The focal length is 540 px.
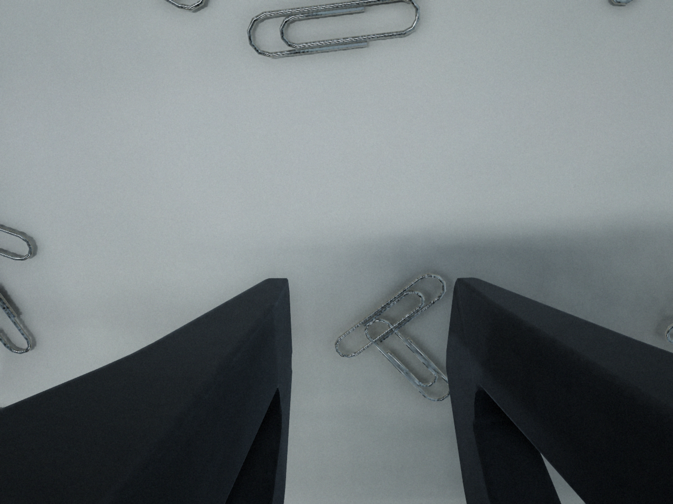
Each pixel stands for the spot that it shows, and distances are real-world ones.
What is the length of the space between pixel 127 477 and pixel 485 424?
0.154 ft

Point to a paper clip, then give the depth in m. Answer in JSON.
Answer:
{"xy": [320, 8], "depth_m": 0.087}

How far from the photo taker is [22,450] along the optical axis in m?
0.023

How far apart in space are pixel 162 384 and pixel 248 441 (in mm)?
14

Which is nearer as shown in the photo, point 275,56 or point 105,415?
point 105,415

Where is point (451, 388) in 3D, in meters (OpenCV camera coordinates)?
(0.015, 0.018, 0.072)

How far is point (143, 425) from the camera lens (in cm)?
2.5

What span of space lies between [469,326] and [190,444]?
0.041 m

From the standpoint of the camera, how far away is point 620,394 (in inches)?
1.23

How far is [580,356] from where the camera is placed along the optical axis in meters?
0.036

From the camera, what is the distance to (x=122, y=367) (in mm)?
34

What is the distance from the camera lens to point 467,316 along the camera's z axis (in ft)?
0.205

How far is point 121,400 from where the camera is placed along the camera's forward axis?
2.8 cm

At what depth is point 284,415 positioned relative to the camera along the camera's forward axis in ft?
0.207

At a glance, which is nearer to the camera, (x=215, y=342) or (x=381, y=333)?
(x=215, y=342)

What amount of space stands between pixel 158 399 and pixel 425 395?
104 mm

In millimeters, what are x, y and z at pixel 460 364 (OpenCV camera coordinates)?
(15, 14, 66)
